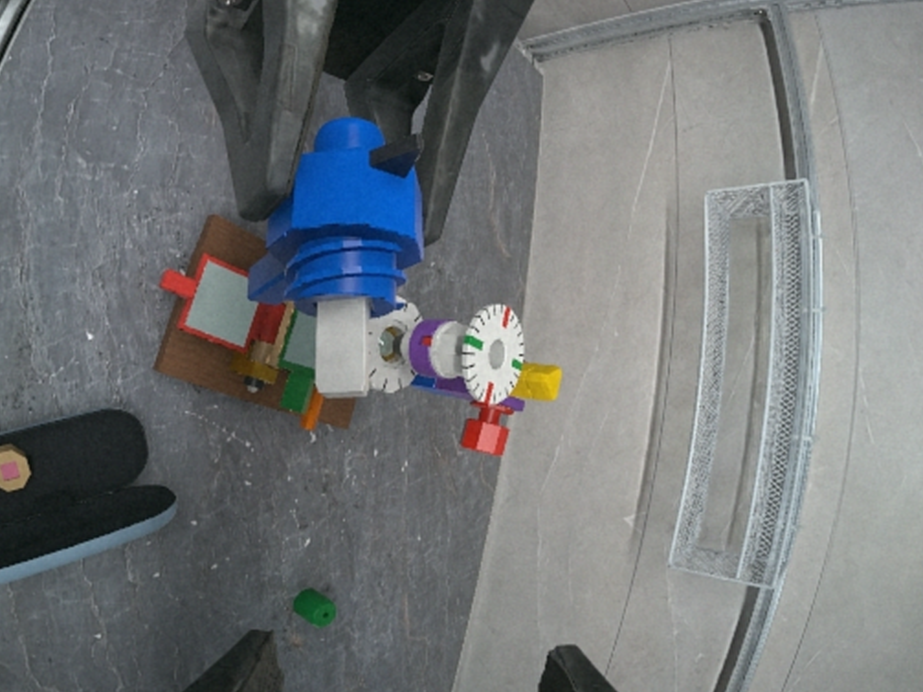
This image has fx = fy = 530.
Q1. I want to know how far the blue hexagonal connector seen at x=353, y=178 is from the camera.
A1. 3.7 inches

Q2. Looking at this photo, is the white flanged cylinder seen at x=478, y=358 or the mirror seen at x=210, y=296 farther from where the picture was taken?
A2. The mirror

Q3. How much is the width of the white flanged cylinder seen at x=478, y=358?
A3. 2.0 inches

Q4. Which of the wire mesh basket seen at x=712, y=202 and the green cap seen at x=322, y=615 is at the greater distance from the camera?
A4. The wire mesh basket

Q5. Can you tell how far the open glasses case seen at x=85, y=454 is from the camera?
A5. 12.8 inches

